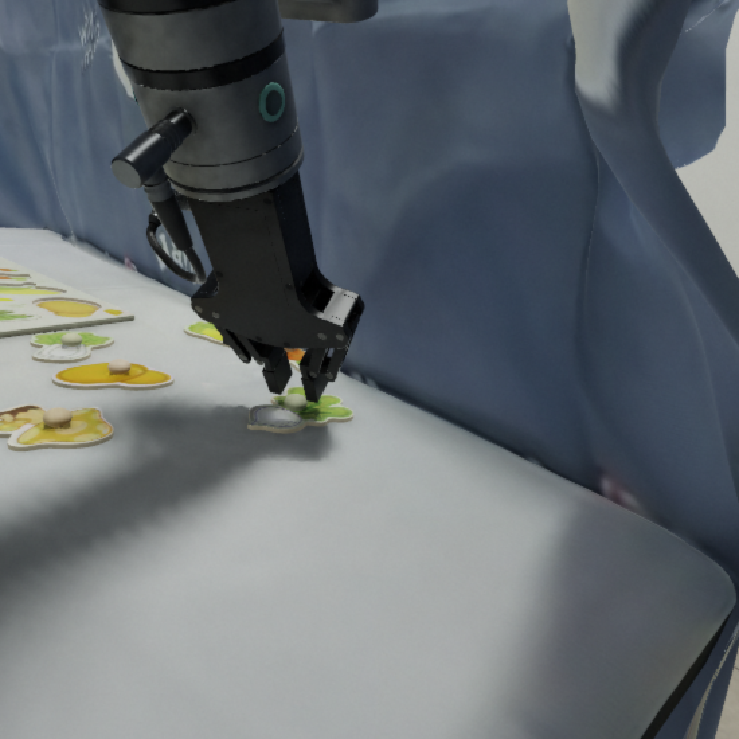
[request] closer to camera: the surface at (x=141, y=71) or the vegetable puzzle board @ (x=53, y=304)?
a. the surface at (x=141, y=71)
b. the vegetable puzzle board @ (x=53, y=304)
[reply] a
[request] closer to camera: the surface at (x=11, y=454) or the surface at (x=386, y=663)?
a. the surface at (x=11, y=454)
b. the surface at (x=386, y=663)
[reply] b
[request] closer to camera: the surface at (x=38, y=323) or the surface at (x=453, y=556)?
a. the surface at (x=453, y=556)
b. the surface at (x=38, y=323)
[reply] a
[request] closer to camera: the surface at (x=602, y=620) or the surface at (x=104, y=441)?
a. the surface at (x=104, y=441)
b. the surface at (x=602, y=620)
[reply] b
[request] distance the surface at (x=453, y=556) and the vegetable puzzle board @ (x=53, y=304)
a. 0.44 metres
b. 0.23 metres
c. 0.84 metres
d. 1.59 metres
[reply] a
